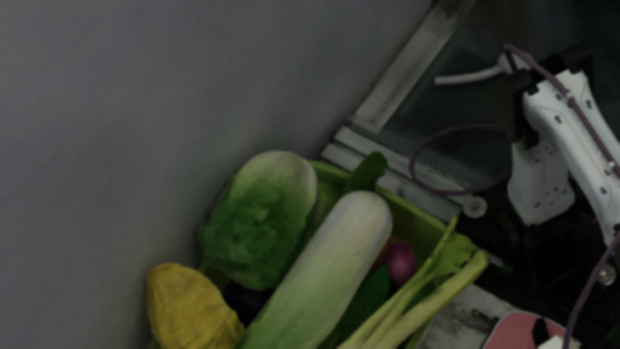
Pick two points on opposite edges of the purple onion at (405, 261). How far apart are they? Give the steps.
Real span ≈ 3.5 cm
Opposite edges: (388, 267), (416, 259)
Apparent span = √((416 - 388)² + (267 - 259)²) = 29 px
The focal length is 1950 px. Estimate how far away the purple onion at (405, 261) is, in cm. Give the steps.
Distance = focal length · real span / apparent span = 1950 · 3.5 / 29 = 235.3 cm
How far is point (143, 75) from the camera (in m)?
2.01
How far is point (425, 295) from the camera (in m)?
2.29
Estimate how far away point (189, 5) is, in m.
2.03
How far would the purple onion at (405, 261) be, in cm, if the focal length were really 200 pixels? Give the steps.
Distance = focal length · real span / apparent span = 200 · 3.5 / 29 = 24.1 cm
